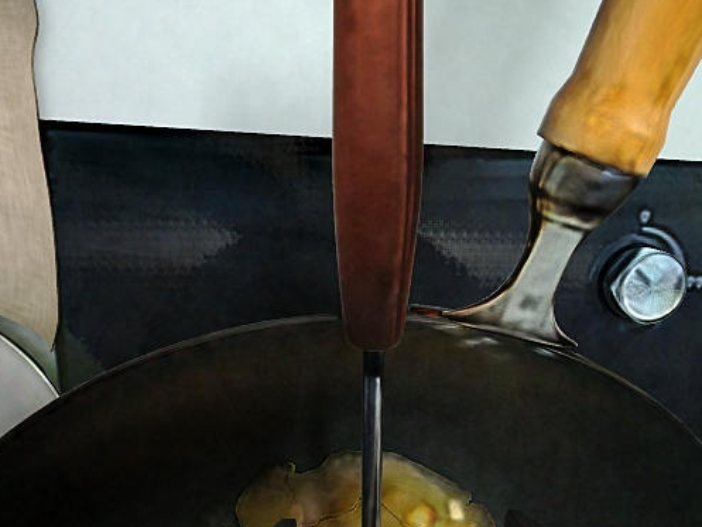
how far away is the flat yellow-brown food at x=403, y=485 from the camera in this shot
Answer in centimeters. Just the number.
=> 28.9
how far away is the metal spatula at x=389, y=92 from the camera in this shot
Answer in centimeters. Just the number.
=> 14.0
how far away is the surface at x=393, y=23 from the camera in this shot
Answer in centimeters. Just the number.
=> 13.4
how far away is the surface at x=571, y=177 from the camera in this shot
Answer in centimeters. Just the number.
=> 16.2
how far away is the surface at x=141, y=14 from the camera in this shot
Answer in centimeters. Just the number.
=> 32.3
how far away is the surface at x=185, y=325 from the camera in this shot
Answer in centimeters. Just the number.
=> 34.2
